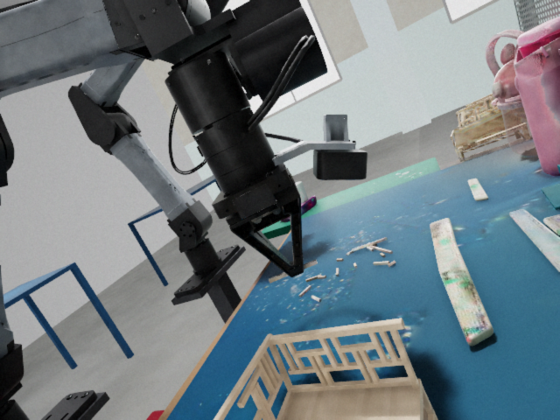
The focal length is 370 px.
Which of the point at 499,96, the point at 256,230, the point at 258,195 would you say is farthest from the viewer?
the point at 499,96

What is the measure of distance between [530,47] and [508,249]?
280 millimetres

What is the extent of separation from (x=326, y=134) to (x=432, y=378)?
22.1cm

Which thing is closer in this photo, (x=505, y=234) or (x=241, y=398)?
(x=241, y=398)

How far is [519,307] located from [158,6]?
382mm

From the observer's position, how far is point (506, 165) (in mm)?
641

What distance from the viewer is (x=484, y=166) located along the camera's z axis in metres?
0.686

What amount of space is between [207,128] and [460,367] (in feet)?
0.925

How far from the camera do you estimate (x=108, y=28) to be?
0.276m

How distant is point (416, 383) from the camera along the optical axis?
227 millimetres

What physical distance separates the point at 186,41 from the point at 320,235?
0.524m

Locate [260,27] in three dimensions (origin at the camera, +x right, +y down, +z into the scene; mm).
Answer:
(-15, -140, 282)

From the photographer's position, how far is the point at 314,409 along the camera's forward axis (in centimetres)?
25.1

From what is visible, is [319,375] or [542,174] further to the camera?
[542,174]

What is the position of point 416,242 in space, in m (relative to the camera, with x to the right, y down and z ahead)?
(0.195, 0.047, 0.527)

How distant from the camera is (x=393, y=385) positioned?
23.5 cm

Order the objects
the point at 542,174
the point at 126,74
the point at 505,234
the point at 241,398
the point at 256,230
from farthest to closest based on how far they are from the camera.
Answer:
the point at 126,74
the point at 542,174
the point at 505,234
the point at 256,230
the point at 241,398

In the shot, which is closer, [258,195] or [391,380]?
[391,380]

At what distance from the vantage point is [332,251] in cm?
63.8

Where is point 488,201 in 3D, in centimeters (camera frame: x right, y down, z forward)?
(30.8, -1.2, 54.3)

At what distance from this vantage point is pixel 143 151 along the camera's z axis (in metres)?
0.768

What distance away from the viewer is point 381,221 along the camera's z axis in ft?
2.182

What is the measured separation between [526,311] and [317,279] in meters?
0.292
